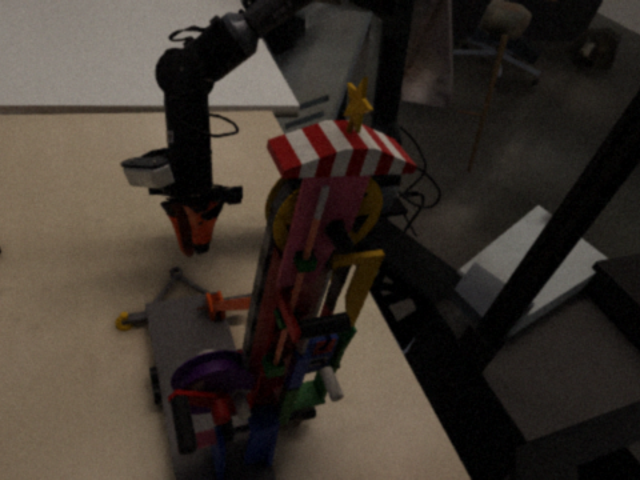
Checking: how far is the chain at (251, 319) from my camera right now? -> About 40.0 cm.
Estimate how far from the lens the purple disc at (218, 370) is. -> About 42.2 cm.
How far apart, point to point, are the purple disc at (218, 370) and the chain at (251, 319)? -> About 6.2 cm.
Give an estimate of the distance between the point at (10, 162) and the red-white striped toy roof at (335, 147). -> About 76.4 cm.
How far from the camera would you say the red-white striped toy roof at (335, 147) is? -> About 28.9 cm.
What's the distance from my viewpoint to the point at (371, 340)? -> About 70.2 cm.
